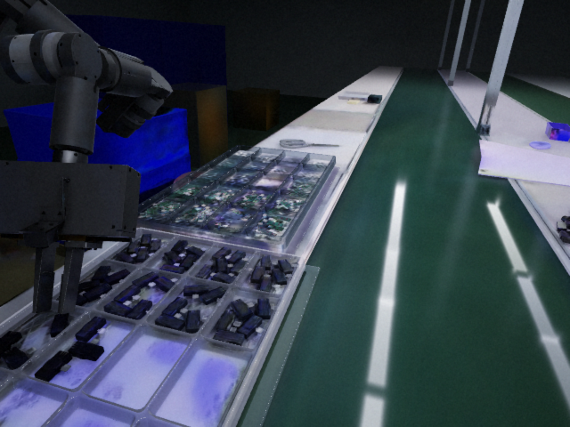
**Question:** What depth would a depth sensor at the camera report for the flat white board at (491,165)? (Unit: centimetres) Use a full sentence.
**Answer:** Along the camera's viewing axis, the flat white board at (491,165) is 111.6 centimeters out.

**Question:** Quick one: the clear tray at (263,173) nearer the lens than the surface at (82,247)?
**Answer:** no

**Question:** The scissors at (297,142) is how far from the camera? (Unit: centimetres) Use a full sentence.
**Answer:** From the lens, the scissors at (297,142) is about 126.9 centimeters away.

